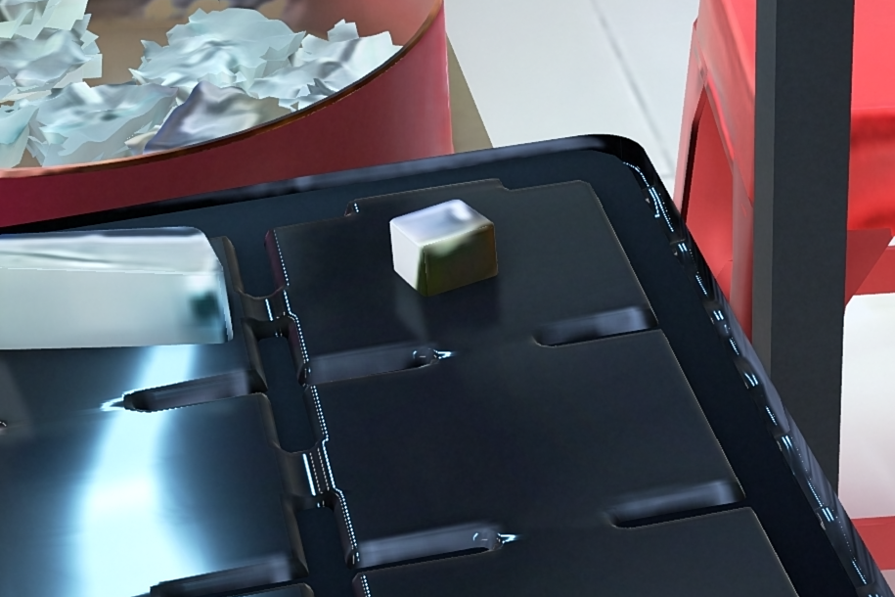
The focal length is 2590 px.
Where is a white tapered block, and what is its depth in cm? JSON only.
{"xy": [146, 285], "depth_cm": 65.6}
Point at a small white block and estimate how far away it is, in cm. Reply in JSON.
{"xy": [441, 246], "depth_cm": 67.1}
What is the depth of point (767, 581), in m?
0.563
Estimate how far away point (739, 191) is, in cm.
164.2
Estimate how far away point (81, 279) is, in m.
0.656
